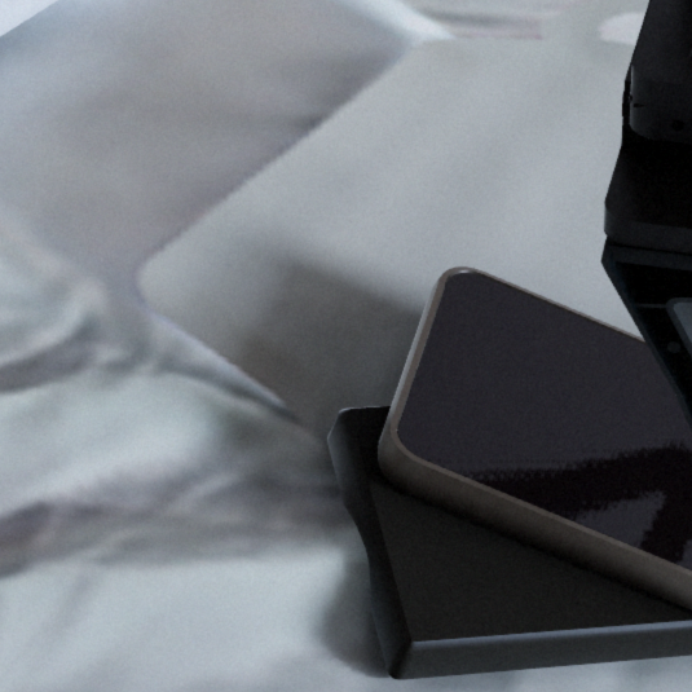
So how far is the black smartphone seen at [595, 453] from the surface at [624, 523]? roughly 2.1 centimeters
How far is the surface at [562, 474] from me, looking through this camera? roughly 71.5 centimeters
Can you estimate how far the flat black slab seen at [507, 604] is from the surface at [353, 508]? roughly 4.0 centimeters
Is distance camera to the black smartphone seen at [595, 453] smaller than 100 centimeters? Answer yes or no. yes
